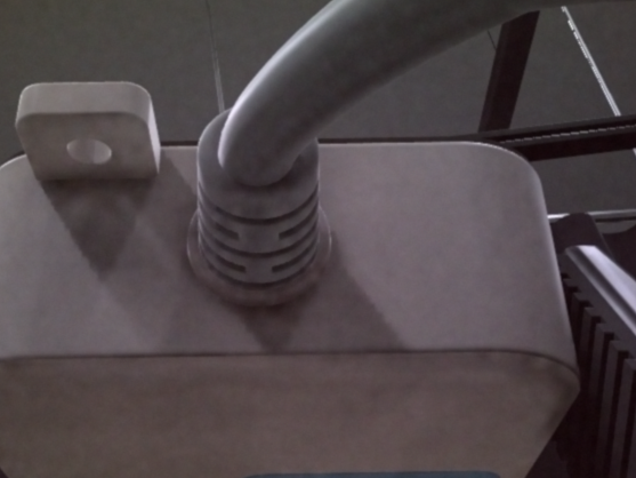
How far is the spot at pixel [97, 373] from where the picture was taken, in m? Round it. 0.09 m
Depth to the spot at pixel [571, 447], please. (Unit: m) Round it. 0.11 m
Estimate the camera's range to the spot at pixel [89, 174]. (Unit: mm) 104 mm
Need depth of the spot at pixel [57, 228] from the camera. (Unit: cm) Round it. 10 cm
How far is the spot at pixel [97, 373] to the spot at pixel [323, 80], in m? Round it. 0.05 m
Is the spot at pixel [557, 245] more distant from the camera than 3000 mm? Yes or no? no
